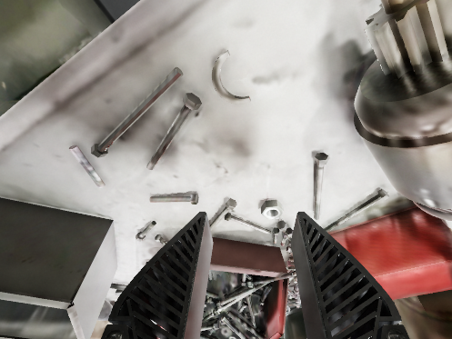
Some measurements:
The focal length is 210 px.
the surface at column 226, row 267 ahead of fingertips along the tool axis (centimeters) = 2
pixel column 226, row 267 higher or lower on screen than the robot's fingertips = lower
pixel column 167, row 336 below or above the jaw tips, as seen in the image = below
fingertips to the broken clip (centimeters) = 8
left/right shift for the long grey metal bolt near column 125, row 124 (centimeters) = 7 left
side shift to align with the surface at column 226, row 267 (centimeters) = 2 left
